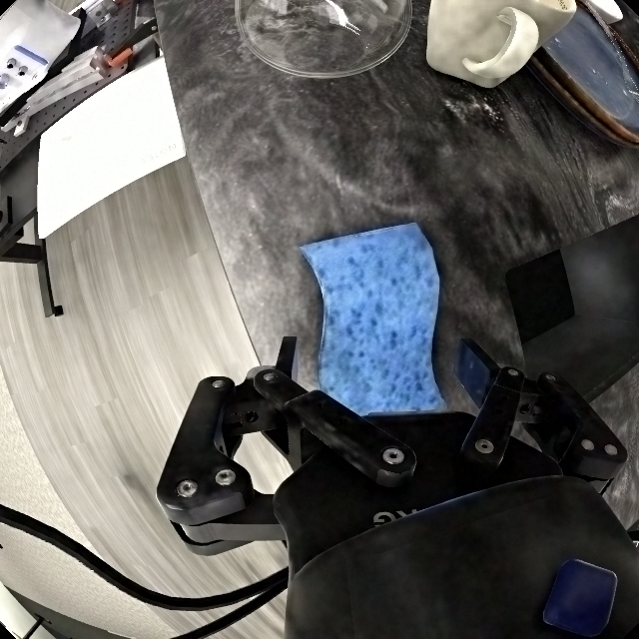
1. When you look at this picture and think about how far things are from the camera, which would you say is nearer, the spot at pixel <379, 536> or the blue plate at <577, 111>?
the spot at pixel <379, 536>
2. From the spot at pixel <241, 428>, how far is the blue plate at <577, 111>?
approximately 33.3 cm
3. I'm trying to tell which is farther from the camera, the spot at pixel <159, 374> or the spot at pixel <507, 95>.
the spot at pixel <159, 374>
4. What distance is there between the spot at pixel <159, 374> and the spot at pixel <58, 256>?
approximately 81.8 cm
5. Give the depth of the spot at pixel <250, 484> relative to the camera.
approximately 6.4 cm
